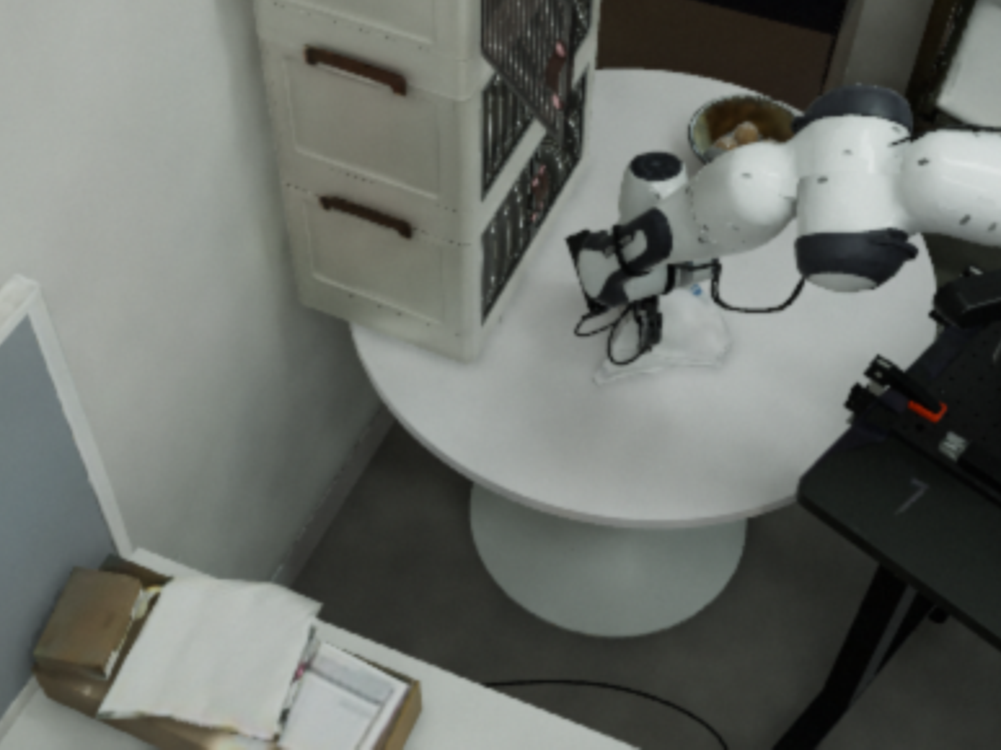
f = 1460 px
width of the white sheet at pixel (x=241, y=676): 0.21 meters
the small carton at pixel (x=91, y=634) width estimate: 0.10 meters
